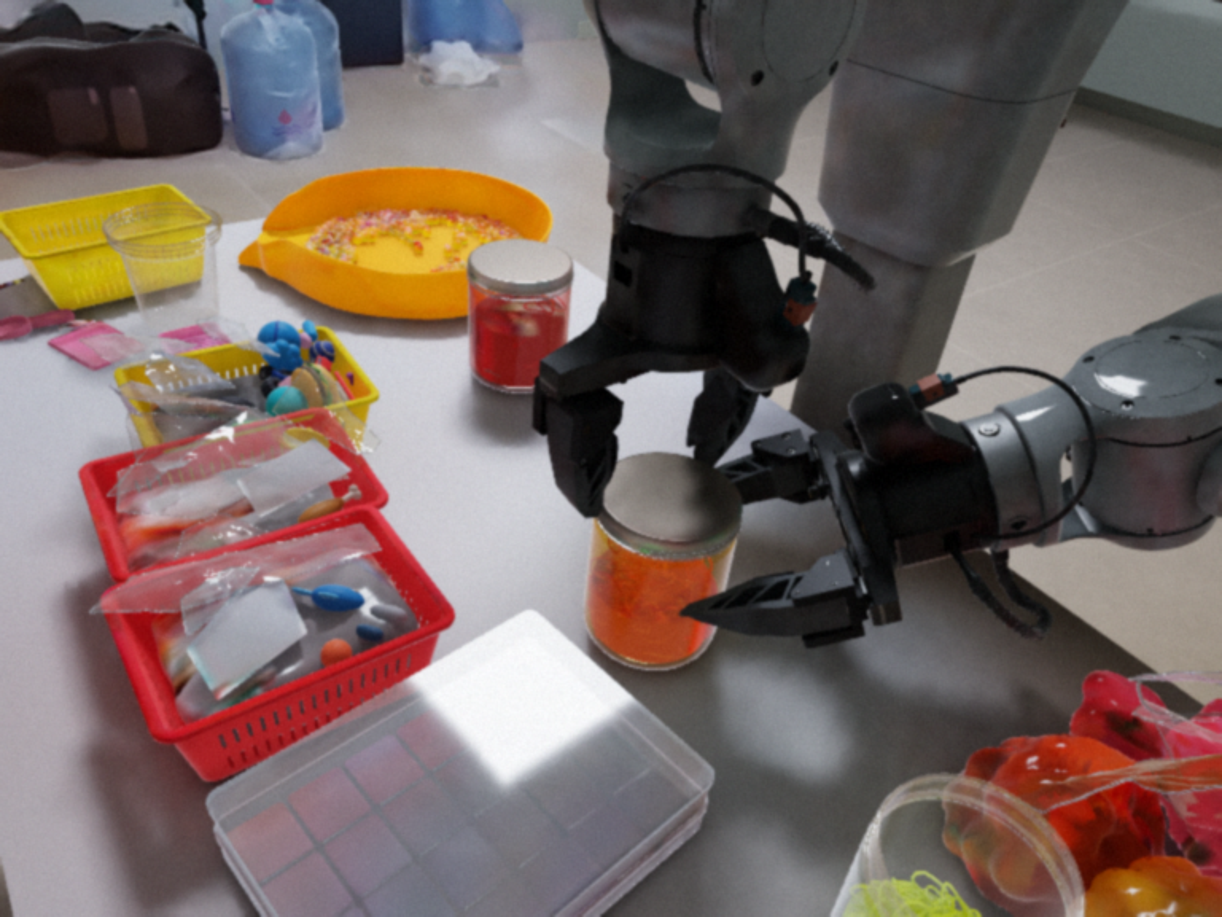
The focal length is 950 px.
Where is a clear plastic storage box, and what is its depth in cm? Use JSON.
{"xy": [532, 737], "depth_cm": 45.8}
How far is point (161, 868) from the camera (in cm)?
43.5
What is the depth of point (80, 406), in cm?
71.6
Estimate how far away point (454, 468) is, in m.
0.69
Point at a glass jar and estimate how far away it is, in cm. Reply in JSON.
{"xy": [537, 331], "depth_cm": 74.7}
